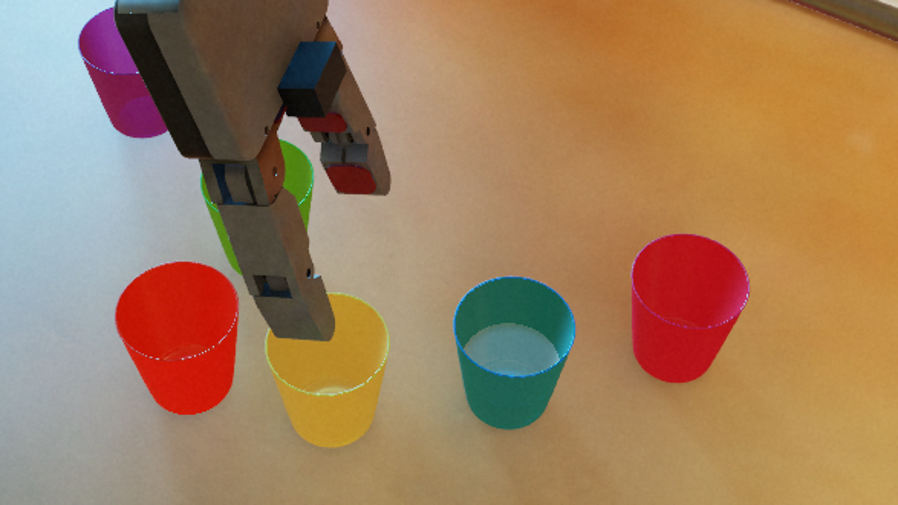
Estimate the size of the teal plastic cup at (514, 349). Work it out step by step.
Physical span ≈ 10.2 cm
Edge pixels: (514, 277), (514, 430)
Span in pixels = 430 - 277 = 153 px
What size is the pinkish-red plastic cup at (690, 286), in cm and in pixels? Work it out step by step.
Physical span ≈ 10.0 cm
Edge pixels: (690, 234), (690, 381)
Span in pixels = 381 - 234 = 147 px
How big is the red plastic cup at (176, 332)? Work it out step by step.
Physical span ≈ 9.9 cm
Edge pixels: (176, 262), (176, 412)
Span in pixels = 412 - 262 = 150 px
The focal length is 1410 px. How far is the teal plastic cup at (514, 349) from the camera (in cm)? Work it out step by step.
Distance = focal length × physical span / span in pixels = 1410 × 10.2 / 153 = 94.0 cm
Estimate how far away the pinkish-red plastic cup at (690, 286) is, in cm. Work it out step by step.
Distance = focal length × physical span / span in pixels = 1410 × 10.0 / 147 = 95.9 cm
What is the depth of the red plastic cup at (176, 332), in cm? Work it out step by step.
Distance = focal length × physical span / span in pixels = 1410 × 9.9 / 150 = 93.1 cm
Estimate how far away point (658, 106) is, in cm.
114.6
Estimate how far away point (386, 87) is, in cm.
114.9
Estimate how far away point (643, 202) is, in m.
1.078
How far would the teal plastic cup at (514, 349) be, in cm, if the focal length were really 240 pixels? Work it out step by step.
Distance = focal length × physical span / span in pixels = 240 × 10.2 / 153 = 16.0 cm
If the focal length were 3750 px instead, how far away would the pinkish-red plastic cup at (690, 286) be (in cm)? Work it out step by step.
Distance = focal length × physical span / span in pixels = 3750 × 10.0 / 147 = 255.1 cm
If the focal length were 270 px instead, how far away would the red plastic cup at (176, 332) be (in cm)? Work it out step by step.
Distance = focal length × physical span / span in pixels = 270 × 9.9 / 150 = 17.8 cm
